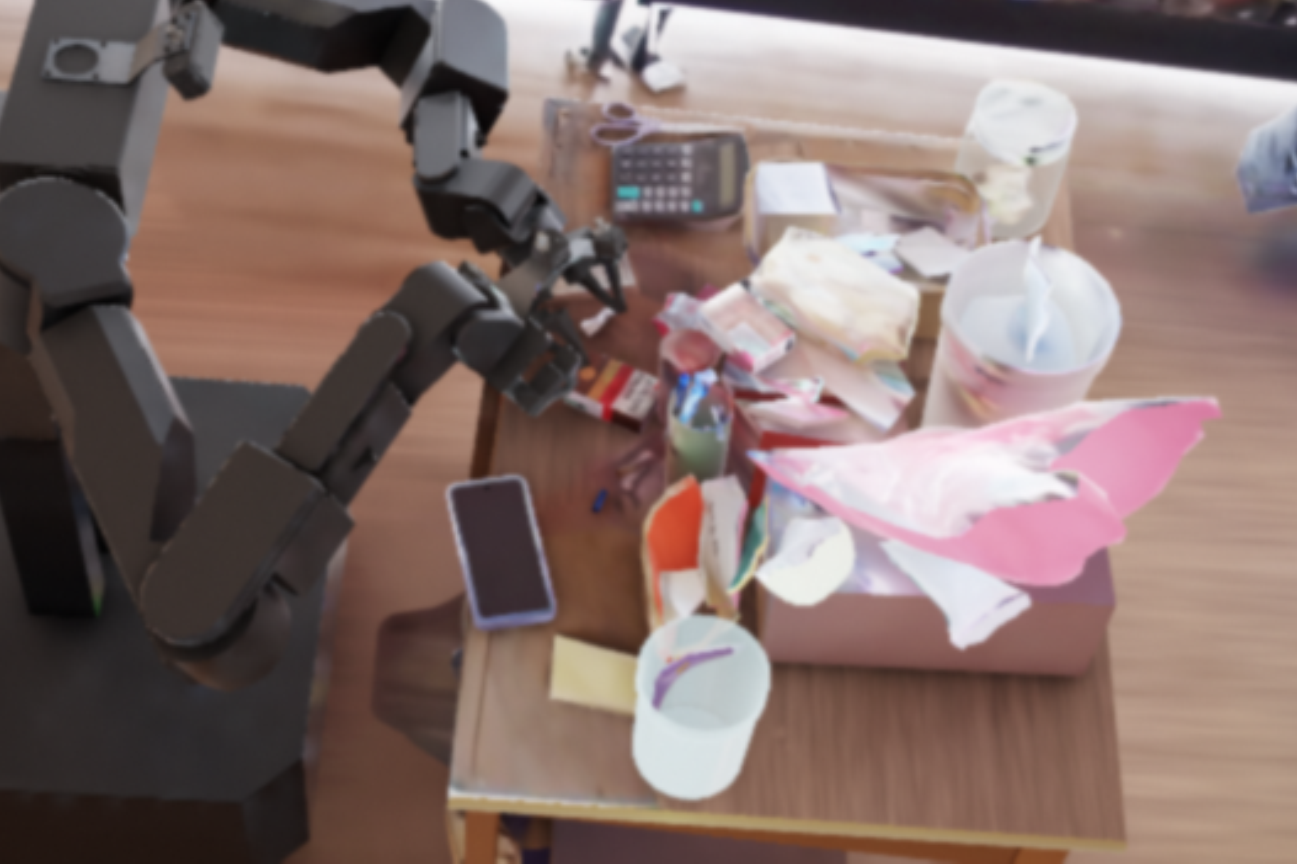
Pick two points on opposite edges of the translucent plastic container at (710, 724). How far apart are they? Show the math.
Physical size ≈ 16.9 cm
Edges: (665, 792), (723, 618)
Size in the image = √((723 − 665)² + (792 − 618)²) = 183 px
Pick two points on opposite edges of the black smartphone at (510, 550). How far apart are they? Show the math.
Physical size ≈ 8.0 cm
Edges: (460, 561), (540, 544)
Size in the image = √((540 − 460)² + (561 − 544)²) = 82 px
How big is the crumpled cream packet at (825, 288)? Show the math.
Physical size ≈ 17.1 cm
Edges: (770, 253), (908, 341)
Size in the image = √((908 − 770)² + (341 − 253)²) = 164 px
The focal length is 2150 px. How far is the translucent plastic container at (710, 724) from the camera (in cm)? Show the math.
Depth = focal length × physical size / size in the image = 2150 × 16.9 / 183 = 198.6 cm
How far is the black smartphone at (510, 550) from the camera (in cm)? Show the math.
Depth = focal length × physical size / size in the image = 2150 × 8.0 / 82 = 209.8 cm
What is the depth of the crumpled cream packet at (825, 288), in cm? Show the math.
Depth = focal length × physical size / size in the image = 2150 × 17.1 / 164 = 224.2 cm
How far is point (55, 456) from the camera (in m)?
2.296
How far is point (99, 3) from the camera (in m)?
1.990
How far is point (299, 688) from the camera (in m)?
2.521
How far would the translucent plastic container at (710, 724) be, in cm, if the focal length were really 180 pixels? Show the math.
Depth = focal length × physical size / size in the image = 180 × 16.9 / 183 = 16.6 cm
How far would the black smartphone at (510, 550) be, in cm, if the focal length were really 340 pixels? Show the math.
Depth = focal length × physical size / size in the image = 340 × 8.0 / 82 = 33.2 cm
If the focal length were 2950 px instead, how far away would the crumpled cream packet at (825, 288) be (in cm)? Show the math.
Depth = focal length × physical size / size in the image = 2950 × 17.1 / 164 = 307.6 cm
